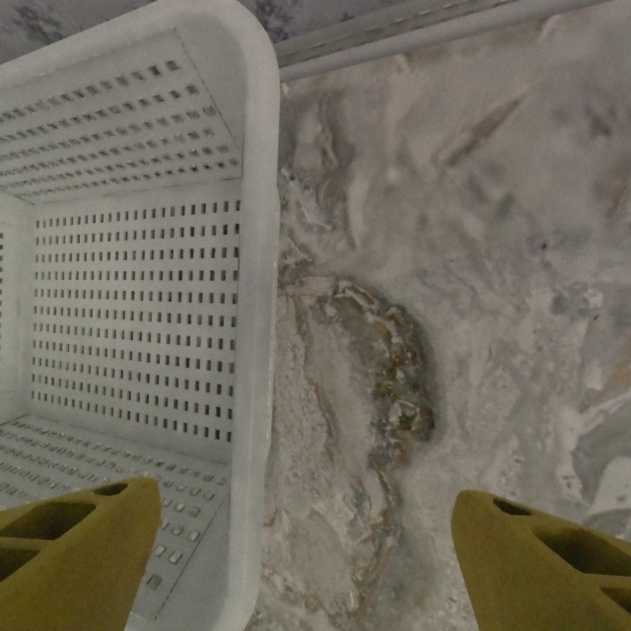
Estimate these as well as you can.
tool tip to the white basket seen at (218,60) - 17 cm
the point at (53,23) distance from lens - 28 cm
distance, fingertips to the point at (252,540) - 5 cm
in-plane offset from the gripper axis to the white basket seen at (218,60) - 4 cm left, 13 cm up
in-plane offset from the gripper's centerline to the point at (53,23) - 20 cm left, 20 cm up
